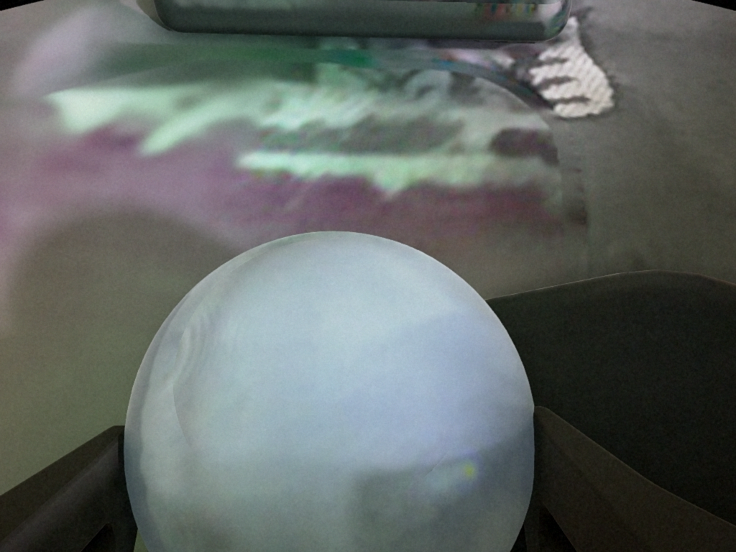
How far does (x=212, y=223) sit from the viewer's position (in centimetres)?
23.2

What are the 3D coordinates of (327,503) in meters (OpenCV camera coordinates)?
(-0.005, 0.026, 0.100)

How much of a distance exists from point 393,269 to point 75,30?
20.1 centimetres

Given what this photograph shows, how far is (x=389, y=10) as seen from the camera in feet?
0.857

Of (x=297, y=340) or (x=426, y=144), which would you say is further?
(x=426, y=144)

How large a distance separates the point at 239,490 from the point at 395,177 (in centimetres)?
14.6

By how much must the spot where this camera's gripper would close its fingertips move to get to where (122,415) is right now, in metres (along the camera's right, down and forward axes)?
(-0.050, 0.006, 0.070)

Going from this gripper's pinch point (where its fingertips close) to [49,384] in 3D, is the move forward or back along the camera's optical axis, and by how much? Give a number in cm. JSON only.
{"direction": "forward", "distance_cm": 7.5}

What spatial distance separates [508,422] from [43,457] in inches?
4.93

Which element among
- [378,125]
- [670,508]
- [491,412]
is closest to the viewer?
[670,508]

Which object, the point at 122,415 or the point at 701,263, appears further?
the point at 701,263

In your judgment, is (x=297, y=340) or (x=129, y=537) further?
(x=129, y=537)

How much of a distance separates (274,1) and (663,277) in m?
0.144

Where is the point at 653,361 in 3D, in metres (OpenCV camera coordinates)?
(0.056, 0.017, 0.173)

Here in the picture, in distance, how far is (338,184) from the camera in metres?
0.237

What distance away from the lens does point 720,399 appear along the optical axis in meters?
0.169

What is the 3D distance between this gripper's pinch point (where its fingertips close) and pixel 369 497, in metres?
0.031

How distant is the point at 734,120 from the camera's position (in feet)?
0.837

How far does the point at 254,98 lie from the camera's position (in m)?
0.258

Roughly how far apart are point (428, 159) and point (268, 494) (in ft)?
0.499

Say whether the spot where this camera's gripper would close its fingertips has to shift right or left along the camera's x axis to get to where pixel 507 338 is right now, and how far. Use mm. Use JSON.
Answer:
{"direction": "right", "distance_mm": 25}

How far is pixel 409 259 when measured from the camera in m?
0.120

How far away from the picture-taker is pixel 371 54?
26.8cm

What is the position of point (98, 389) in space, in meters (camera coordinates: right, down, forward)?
(-0.063, 0.026, 0.205)

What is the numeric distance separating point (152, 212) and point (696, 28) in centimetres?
17.9

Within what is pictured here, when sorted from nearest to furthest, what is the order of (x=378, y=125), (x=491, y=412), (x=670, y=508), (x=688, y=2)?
1. (x=670, y=508)
2. (x=491, y=412)
3. (x=378, y=125)
4. (x=688, y=2)

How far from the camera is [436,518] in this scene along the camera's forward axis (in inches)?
4.09
